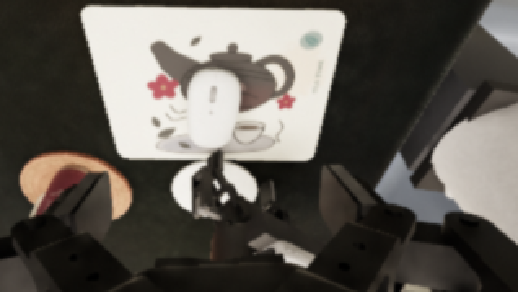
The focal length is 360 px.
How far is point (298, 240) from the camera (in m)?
0.353
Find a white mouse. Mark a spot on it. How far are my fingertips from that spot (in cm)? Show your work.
Where the fingertips would meet: pixel (216, 184), depth: about 15.4 cm
White mouse: pixel (212, 123), depth: about 40.9 cm
Ahead = object depth - fingertip depth = 40.9 - 15.4 = 25.5 cm
Right of the fingertips: about -1.5 cm
Down from the fingertips: about -3.6 cm
Straight-line distance = sqrt(ahead^2 + right^2 + down^2) = sqrt(25.5^2 + (-1.5)^2 + (-3.6)^2) = 25.8 cm
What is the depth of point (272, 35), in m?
0.371
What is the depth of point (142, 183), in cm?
53.1
